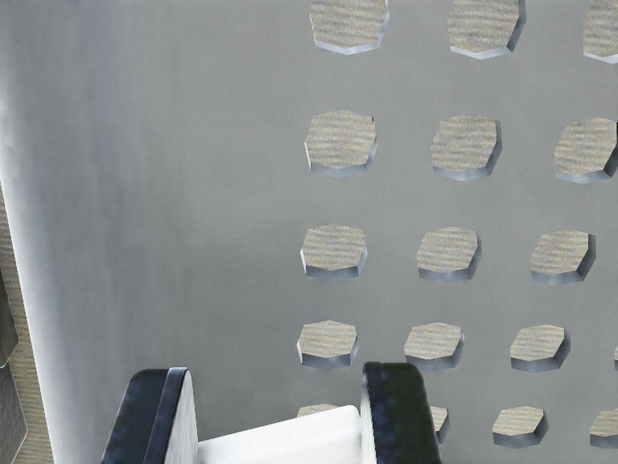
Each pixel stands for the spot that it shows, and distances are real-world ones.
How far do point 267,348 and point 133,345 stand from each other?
0.090 feet

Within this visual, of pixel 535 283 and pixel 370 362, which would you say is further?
pixel 535 283

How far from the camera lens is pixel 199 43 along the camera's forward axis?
11.4cm

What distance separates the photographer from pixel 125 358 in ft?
0.48

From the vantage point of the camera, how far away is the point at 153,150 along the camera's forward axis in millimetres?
123

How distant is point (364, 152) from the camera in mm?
594

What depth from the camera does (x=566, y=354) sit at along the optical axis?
148 mm

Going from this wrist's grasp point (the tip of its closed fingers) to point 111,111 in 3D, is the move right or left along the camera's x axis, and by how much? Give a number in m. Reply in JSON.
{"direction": "left", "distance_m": 0.030}

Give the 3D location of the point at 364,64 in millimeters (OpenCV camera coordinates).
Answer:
(9, -28, 117)

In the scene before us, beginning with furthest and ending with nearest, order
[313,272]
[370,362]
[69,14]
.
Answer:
[313,272], [69,14], [370,362]

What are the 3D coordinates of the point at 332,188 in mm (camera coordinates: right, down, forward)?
(4, -8, 127)

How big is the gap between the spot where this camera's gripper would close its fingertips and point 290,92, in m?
0.06

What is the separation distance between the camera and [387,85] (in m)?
0.12

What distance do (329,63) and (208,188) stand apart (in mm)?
31

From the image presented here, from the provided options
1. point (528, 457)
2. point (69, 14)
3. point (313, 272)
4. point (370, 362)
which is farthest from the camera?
point (528, 457)

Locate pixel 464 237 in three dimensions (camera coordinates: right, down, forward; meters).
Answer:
(0.140, 0.005, 0.632)

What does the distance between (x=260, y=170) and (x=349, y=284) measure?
0.098ft

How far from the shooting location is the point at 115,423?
0.07m

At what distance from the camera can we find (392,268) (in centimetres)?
13.6

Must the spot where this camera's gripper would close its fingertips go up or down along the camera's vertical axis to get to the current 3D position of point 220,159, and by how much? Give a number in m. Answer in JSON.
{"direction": "up", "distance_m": 0.036}

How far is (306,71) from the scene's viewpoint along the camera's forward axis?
0.12 metres

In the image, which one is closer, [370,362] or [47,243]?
[370,362]

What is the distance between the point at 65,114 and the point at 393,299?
70 mm

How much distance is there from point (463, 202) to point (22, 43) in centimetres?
8.2

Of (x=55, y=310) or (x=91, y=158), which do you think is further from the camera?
(x=55, y=310)

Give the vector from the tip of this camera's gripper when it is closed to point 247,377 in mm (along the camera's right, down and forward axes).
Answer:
(-9, 8, 66)
